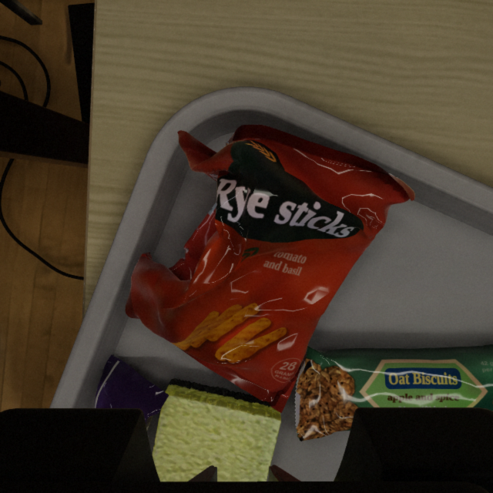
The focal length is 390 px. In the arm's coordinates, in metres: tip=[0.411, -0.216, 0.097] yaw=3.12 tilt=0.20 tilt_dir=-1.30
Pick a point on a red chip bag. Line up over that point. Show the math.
Red chip bag: at (310, 242)
Going straight down, the gripper lands at: (249, 385)
Error right in the image ≈ 0.027 m
Error up in the image ≈ 0.084 m
Image right, in the arm's axes = (cos(yaw), sin(yaw)) = (cos(3.12), sin(3.12)) = (-1.000, 0.022)
Image up, in the arm's axes = (-sin(yaw), cos(yaw)) = (-0.022, -1.000)
Move = error right × image right + error up × image up = 0.027 × (-1.000, 0.022) + 0.084 × (-0.022, -1.000) = (-0.029, -0.083) m
Target = tip + move = (0.411, -0.216) + (-0.029, -0.083) = (0.382, -0.299) m
Distance to move = √((-0.029)² + (-0.083)²) = 0.088 m
Lined up to begin with (within 0.02 m)? 0.088 ≥ 0.02, so no
